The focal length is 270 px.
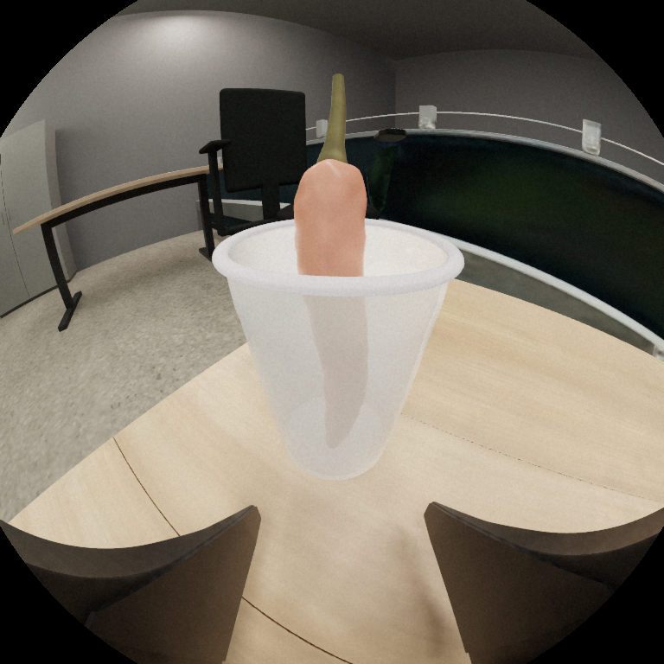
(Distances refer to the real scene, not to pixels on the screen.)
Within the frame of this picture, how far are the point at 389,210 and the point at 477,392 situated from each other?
1.03m

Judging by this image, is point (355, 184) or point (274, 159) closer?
point (355, 184)

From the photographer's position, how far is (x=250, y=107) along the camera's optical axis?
0.76 m

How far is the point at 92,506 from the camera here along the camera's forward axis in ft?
0.30

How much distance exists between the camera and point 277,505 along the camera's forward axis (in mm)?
119

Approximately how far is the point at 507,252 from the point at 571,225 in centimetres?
24.4

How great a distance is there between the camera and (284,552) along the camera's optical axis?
9.6 cm

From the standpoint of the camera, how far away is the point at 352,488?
0.13m

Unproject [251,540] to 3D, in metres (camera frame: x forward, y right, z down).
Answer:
(0.078, -0.032, 0.082)

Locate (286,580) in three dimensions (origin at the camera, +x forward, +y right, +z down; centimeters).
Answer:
(8.4, -2.1, 11.6)

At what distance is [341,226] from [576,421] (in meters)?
0.24

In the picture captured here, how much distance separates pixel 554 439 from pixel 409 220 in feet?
3.29

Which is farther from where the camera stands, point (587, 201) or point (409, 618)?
point (587, 201)

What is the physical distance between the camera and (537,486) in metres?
0.11

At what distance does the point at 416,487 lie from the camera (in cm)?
12.7

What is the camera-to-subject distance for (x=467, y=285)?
36.4 cm

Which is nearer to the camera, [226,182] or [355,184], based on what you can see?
[355,184]
